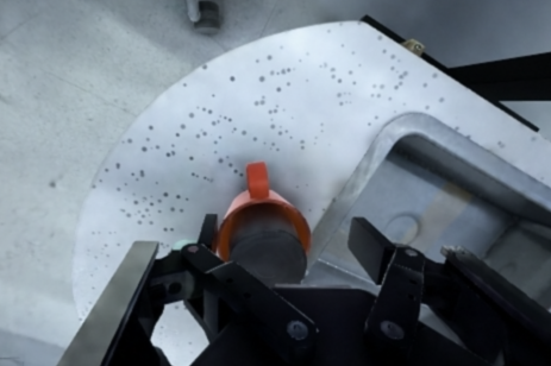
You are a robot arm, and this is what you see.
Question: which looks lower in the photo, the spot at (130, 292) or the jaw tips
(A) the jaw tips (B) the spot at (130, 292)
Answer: (B) the spot at (130, 292)

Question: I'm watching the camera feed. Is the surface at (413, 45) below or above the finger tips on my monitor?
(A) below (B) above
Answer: (B) above

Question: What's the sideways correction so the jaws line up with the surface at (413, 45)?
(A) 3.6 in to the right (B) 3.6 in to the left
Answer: (A) 3.6 in to the right

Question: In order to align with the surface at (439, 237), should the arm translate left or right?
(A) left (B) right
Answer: (B) right

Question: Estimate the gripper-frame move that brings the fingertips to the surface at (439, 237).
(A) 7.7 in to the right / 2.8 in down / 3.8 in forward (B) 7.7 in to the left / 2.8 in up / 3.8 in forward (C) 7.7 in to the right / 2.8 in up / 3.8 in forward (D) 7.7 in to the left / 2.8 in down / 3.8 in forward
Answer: (A) 7.7 in to the right / 2.8 in down / 3.8 in forward

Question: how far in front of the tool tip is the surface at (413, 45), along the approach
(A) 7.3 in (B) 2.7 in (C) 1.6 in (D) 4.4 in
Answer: (C) 1.6 in

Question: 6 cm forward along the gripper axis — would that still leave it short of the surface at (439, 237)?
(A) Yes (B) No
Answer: (A) Yes

